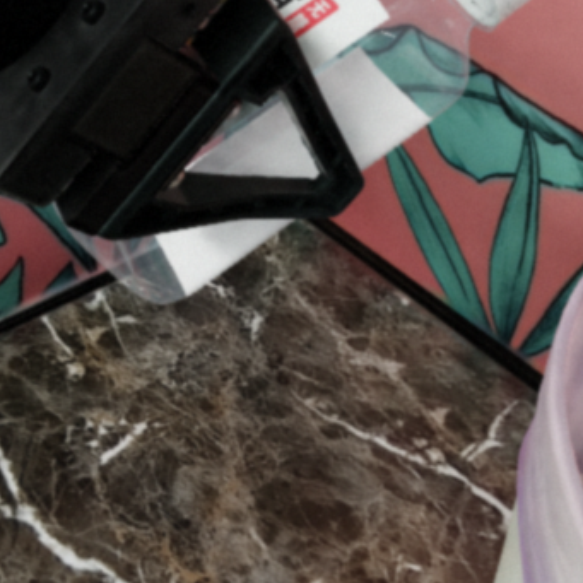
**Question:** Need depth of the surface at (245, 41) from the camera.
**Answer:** 193 millimetres

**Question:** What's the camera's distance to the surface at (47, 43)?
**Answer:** 192 millimetres

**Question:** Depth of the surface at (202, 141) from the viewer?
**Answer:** 204 millimetres

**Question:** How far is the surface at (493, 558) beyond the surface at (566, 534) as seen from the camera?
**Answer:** 323 millimetres

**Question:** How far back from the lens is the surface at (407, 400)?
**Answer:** 637 millimetres

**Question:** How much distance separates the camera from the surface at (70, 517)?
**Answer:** 560 millimetres

